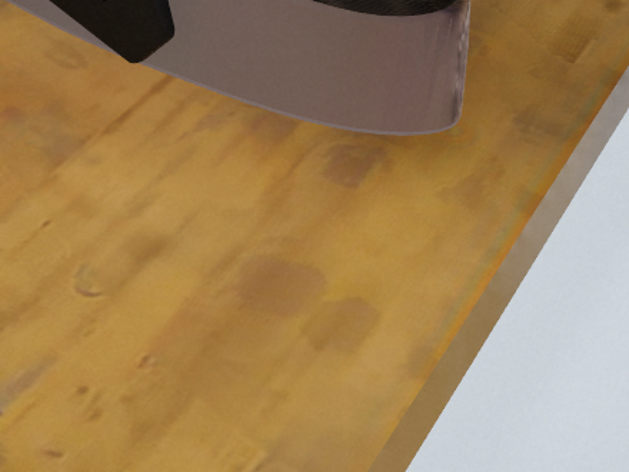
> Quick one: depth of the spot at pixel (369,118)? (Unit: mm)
288 mm
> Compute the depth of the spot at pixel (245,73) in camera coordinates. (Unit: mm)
288 mm
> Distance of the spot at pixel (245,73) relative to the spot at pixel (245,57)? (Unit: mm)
4 mm
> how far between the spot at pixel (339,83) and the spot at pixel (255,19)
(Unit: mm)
23 mm
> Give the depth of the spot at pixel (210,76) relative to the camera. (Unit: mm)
292 mm
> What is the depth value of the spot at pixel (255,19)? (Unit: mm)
281 mm
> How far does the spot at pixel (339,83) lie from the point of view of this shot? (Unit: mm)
283 mm
